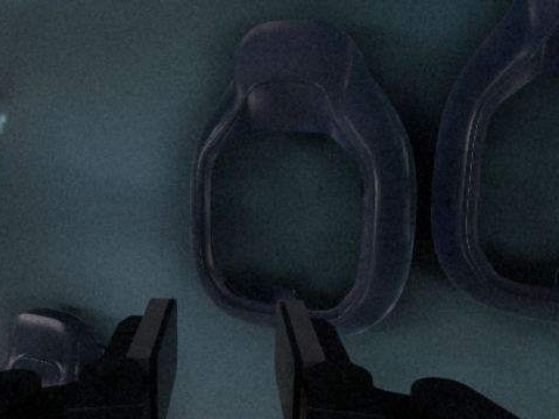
What's the vertical misalignment between the gripper heading and the dark blue housing seen at (327,69), seen in the wrist cam?
[A] 7.1 centimeters down
[B] 7.1 centimeters up
B

What advance is still needed to bring the fingertips level with the spot at (203,225)?
[A] 4.0 centimeters
[B] 8.0 centimeters
[C] 5.7 centimeters
B

Estimate the gripper-frame move that brings the fingertips to the spot at (393,184).
[A] 5.7 centimeters left, then 3.2 centimeters down, then 5.7 centimeters forward
[B] 5.7 centimeters left, then 3.2 centimeters up, then 5.7 centimeters forward
[C] 5.7 centimeters right, then 3.2 centimeters up, then 5.7 centimeters forward
[D] 5.7 centimeters right, then 3.2 centimeters down, then 5.7 centimeters forward
C

Left or right: where is the dark blue housing seen at (327,69) relative to the jaws?
[A] right
[B] left
A

How far must the jaws travel forward to reach the level of the dark blue housing seen at (327,69)?
[A] 48.3 centimeters
[B] 6.8 centimeters
[C] 13.0 centimeters
[D] 25.1 centimeters
B

